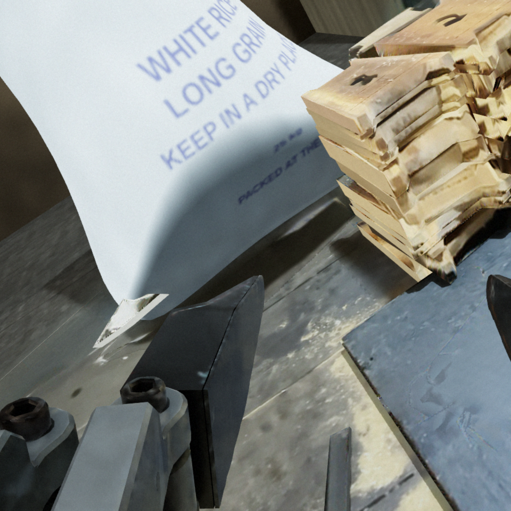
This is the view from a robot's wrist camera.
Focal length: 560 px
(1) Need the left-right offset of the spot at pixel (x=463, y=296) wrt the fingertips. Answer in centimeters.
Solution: 11.5 right
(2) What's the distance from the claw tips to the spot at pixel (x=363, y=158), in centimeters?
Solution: 43.0
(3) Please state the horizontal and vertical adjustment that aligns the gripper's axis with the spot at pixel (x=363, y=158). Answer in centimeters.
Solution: 1.9 right, then 4.2 down
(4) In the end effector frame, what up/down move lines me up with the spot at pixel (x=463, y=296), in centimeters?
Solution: 16.6 down
